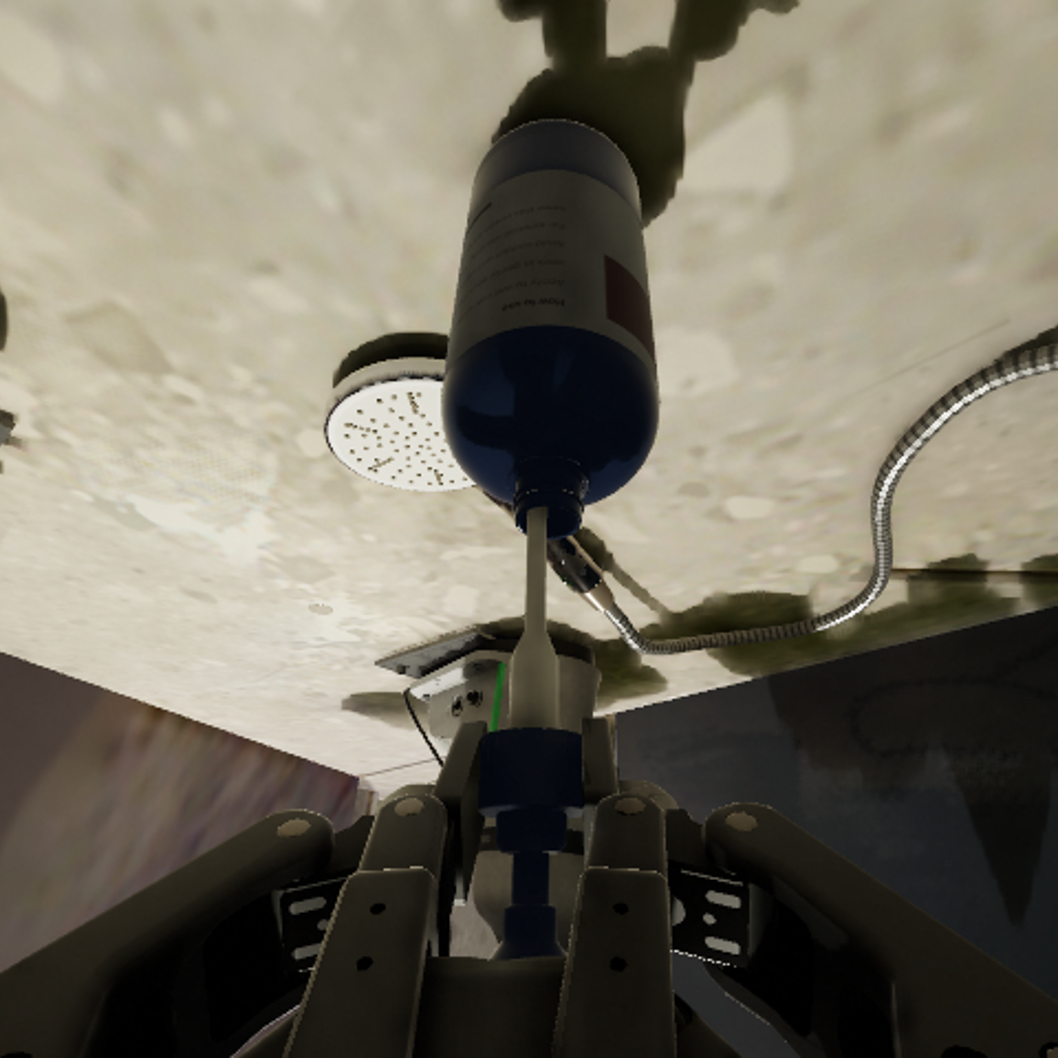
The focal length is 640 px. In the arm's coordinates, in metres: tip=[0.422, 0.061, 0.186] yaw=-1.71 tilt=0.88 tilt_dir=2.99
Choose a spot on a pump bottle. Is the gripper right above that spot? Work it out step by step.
Pump bottle: pixel (574, 395)
Where the gripper would land: (550, 220)
Error right in the picture ≈ 0.010 m
Error up in the picture ≈ 0.032 m (as if seen from straight overhead; perspective puts the point's pixel below the landing spot)
Picture right, in the arm's axes = (cos(yaw), sin(yaw)) = (cos(-1.71), sin(-1.71)) = (-0.139, -0.990)
Picture up, in the arm's axes = (-sin(yaw), cos(yaw)) = (0.990, -0.139)
Move = error right × picture right + error up × picture up = 0.010 × (-0.139, -0.990) + 0.032 × (0.990, -0.139) = (0.030, -0.014) m
New position = tip + move = (0.422, 0.061) + (0.030, -0.014) = (0.452, 0.047) m
Length of the move = √(0.030² + (-0.014)²) = 0.033 m
Lined up (within 0.02 m)? 0.033 ≥ 0.02, so no
